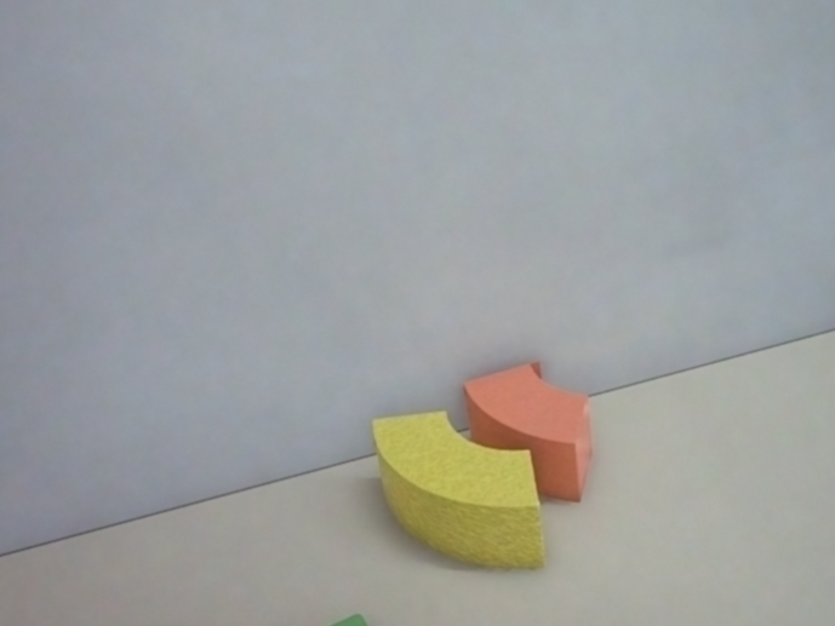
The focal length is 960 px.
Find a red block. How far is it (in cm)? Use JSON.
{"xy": [498, 407], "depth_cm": 62.8}
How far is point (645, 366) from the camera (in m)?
0.714
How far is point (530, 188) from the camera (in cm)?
62.1
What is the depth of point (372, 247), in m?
0.609
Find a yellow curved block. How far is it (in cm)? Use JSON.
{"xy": [429, 494], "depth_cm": 56.5}
